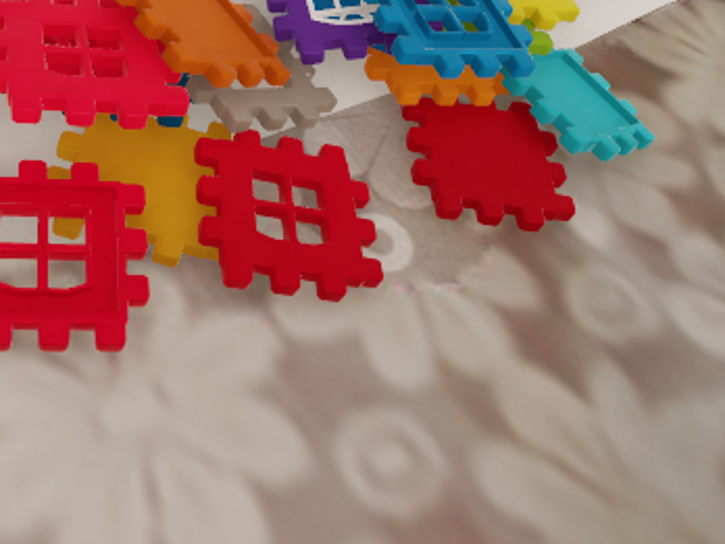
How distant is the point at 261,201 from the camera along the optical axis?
284 millimetres

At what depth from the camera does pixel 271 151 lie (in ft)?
0.97

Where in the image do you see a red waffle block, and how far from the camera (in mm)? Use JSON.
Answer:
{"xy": [98, 301], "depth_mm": 252}

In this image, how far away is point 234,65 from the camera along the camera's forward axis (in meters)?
0.29

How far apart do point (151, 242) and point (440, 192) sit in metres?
0.10

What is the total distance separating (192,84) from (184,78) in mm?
13

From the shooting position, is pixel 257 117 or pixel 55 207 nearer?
pixel 55 207

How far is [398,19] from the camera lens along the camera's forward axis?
30.9 centimetres

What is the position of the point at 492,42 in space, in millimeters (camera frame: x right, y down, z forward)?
(42, -75, 326)

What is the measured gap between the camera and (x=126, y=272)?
0.837 ft

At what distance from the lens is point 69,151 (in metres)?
0.28

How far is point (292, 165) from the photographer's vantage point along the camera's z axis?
0.973 feet

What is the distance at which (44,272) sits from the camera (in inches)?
9.74

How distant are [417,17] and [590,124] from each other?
7.9cm

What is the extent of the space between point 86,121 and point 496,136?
0.15 metres

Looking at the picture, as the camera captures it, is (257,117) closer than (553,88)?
Yes

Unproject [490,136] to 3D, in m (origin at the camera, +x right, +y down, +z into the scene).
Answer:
(0.043, -0.046, 0.340)

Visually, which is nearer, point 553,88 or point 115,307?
point 115,307
